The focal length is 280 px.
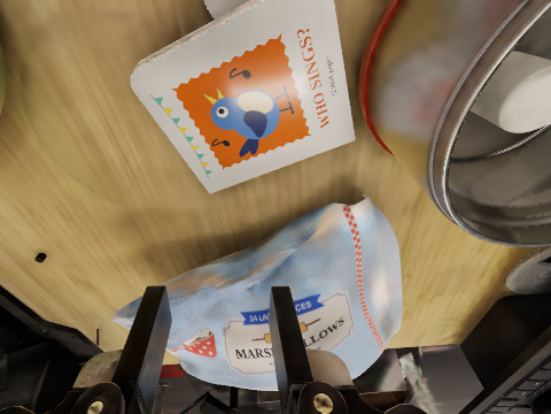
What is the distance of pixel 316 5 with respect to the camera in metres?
0.120

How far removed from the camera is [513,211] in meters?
0.146

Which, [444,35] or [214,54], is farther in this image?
[214,54]

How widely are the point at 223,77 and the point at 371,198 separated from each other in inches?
5.60

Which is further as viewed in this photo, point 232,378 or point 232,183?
point 232,378

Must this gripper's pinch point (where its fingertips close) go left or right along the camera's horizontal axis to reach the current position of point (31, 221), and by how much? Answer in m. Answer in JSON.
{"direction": "left", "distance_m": 0.175}

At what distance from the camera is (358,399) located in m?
0.078

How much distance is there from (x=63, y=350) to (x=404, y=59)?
43.7 centimetres

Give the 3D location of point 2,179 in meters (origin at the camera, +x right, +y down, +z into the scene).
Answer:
(-0.197, -0.019, 0.177)

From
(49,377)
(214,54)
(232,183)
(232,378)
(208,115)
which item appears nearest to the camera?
(214,54)

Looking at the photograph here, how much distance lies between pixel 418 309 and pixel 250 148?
0.278 m

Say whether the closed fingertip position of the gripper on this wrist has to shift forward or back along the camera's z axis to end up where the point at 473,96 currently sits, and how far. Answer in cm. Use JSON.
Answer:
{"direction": "back", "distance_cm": 2.5}

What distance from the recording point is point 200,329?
0.196m

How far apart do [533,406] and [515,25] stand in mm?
397

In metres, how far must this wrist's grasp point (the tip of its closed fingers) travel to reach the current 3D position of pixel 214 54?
0.109

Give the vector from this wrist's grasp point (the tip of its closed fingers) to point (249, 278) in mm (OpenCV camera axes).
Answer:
(4, 12, 80)

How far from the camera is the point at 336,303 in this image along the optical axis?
0.191 m

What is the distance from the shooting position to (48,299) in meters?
0.267

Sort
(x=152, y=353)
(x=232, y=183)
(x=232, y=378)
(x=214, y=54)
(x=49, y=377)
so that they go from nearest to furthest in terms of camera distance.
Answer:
(x=152, y=353) < (x=214, y=54) < (x=232, y=183) < (x=232, y=378) < (x=49, y=377)

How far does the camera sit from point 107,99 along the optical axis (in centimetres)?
15.3

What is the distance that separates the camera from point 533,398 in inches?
12.44

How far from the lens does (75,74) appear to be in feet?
0.468

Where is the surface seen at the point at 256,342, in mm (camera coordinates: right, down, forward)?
(-15, 96, 197)

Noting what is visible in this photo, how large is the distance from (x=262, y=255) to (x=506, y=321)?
0.902ft

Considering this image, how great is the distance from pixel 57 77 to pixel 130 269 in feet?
0.560

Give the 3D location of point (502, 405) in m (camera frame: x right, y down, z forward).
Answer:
(0.236, 0.211, 0.331)

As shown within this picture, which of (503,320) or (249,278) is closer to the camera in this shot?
(249,278)
